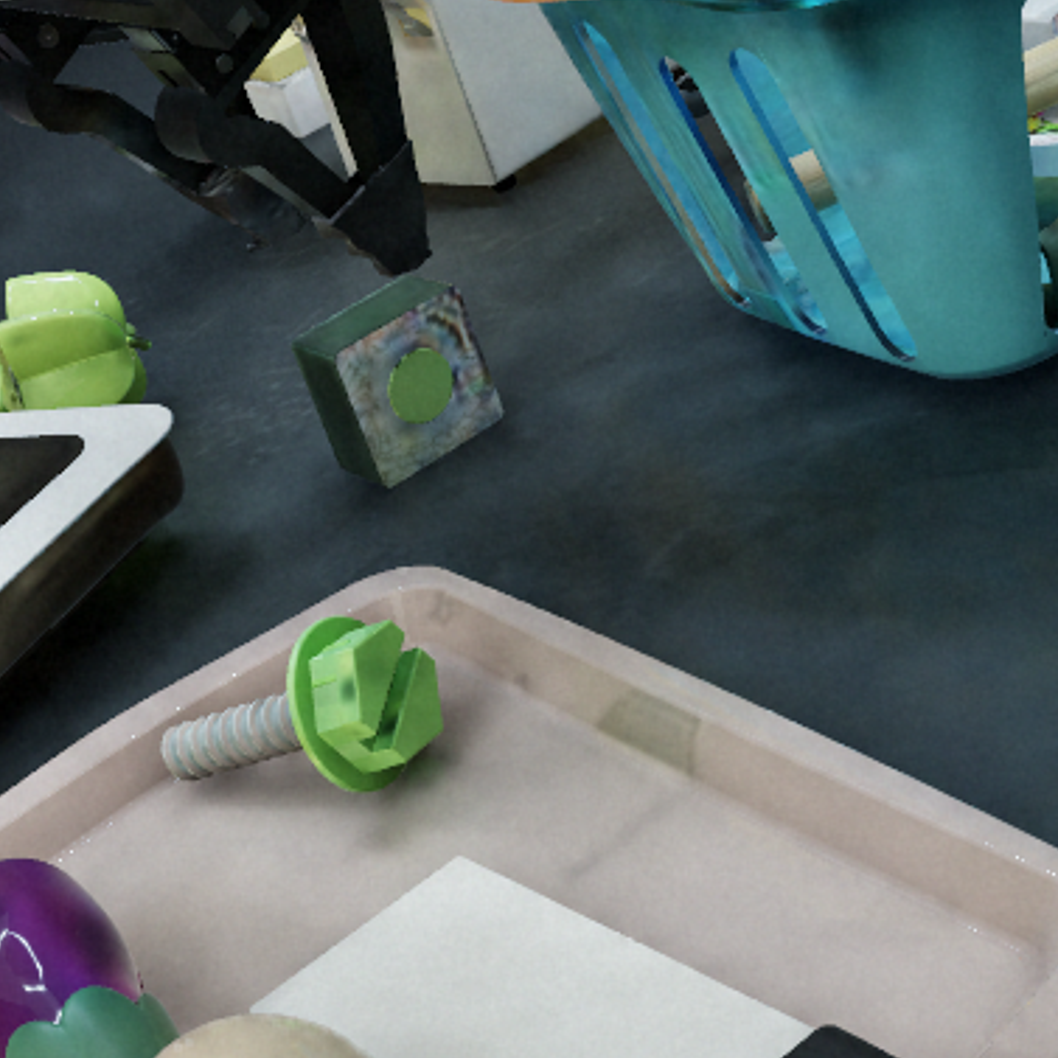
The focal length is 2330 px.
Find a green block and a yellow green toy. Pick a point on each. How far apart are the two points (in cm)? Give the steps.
Green block: pixel (399, 357), depth ≈ 55.5 cm
Yellow green toy: pixel (46, 335), depth ≈ 62.2 cm
Gap across the image ≈ 9.5 cm
Depth gap = 62.2 − 55.5 = 6.7 cm
Distance = √(gap across the image² + depth gap²) = √(9.5² + 6.7²) = 11.6 cm
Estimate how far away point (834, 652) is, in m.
0.434
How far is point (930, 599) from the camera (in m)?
0.439
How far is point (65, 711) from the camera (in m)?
0.518
